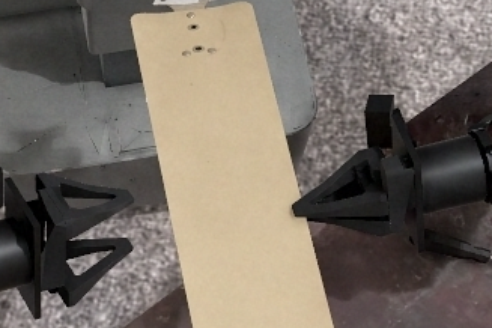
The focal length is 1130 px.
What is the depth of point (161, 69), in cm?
113.4
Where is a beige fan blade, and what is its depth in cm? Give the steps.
Pixel: (215, 106)
Edge pixels: (173, 230), (291, 206)
Apparent size = sqrt((291 - 173)^2 + (230 - 206)^2) = 120 px
Physical size ≈ 10.5 cm
Depth = focal length * physical size / apparent size = 1130 * 10.5 / 120 = 98.9 cm
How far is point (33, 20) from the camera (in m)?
1.76
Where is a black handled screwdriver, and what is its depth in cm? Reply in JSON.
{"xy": [453, 246], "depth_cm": 116.2}
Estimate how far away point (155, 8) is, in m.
1.51
